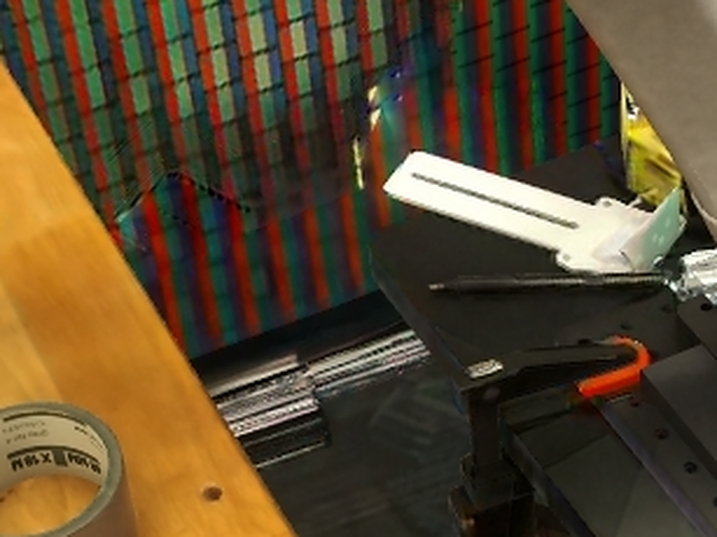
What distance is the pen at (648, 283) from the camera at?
about 107.0 cm
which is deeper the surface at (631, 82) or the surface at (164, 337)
the surface at (164, 337)
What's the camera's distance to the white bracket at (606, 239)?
about 110.4 cm
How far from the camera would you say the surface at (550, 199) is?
about 113.2 cm
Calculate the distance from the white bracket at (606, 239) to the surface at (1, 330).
about 33.9 cm
